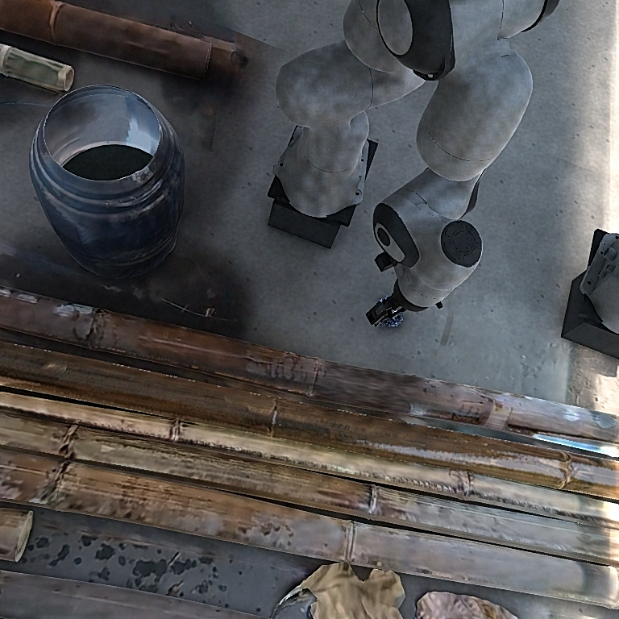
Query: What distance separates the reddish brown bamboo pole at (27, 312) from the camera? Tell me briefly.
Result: That's 1.25 meters.
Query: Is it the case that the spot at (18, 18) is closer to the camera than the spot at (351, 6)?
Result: no
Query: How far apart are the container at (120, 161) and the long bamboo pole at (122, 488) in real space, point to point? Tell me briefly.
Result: Best guess: 0.59 meters.
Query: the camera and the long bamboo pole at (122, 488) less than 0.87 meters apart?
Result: no
